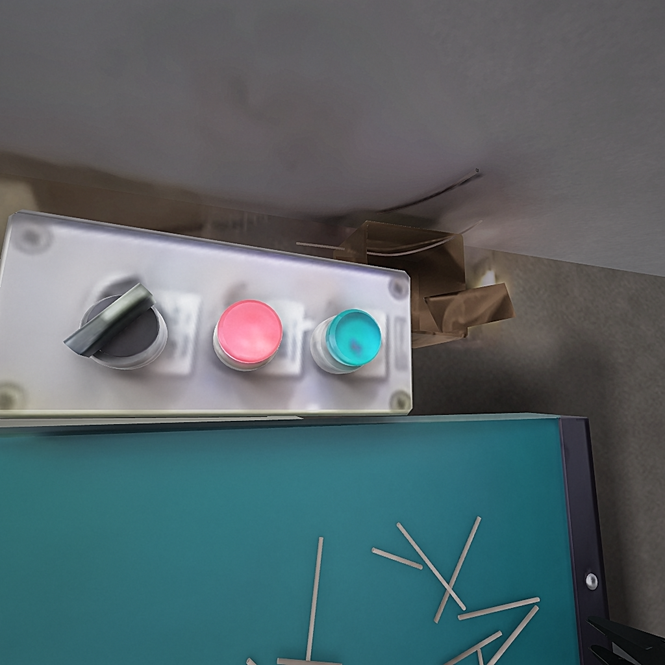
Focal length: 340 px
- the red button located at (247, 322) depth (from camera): 12.6 cm.
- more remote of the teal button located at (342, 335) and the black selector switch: The teal button.
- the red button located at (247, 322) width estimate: 2.4 cm.
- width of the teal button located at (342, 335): 2.4 cm.
